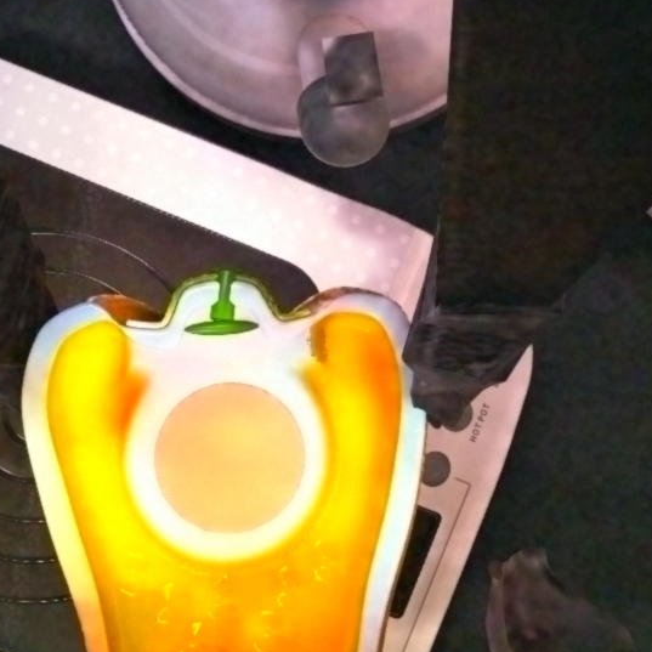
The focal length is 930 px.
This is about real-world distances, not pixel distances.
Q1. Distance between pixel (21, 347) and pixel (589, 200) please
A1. ~0.075 meters

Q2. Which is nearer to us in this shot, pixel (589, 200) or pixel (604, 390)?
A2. pixel (589, 200)

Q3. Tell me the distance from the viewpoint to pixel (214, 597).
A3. ~0.109 meters

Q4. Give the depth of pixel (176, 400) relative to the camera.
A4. ~0.112 meters

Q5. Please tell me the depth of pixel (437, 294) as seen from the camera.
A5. ~0.086 meters

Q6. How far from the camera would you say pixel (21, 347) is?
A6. ~0.116 meters

